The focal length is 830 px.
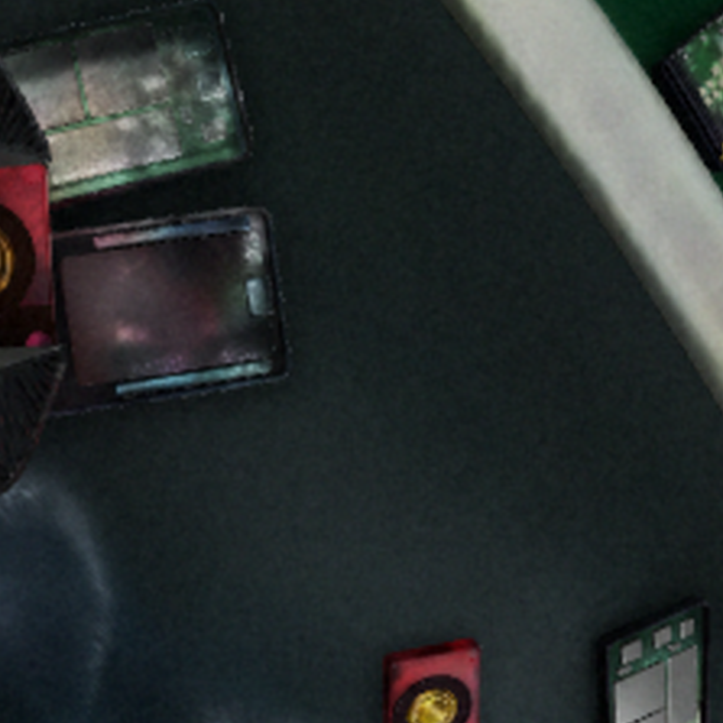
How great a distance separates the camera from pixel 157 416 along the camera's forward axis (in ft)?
0.773

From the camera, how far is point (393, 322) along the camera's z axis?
0.253 meters

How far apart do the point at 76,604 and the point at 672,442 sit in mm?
212

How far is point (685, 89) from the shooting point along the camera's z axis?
28.3 centimetres

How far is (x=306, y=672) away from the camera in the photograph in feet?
0.851

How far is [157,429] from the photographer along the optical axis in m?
0.236

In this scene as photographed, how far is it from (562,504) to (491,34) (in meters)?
0.160

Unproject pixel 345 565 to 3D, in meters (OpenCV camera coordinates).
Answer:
(-0.005, 0.065, 0.259)

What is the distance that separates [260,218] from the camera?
233 millimetres

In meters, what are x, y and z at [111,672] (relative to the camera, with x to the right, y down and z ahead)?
(-0.076, 0.100, 0.241)

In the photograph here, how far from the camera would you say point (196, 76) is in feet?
0.718

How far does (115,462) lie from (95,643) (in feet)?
0.196

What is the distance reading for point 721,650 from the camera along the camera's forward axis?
1.030 feet

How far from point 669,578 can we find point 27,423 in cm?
24.2

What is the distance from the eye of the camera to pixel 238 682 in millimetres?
253

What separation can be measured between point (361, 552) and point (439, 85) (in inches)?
5.89

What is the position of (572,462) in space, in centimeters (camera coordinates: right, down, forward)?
(7.2, 3.6, 27.9)
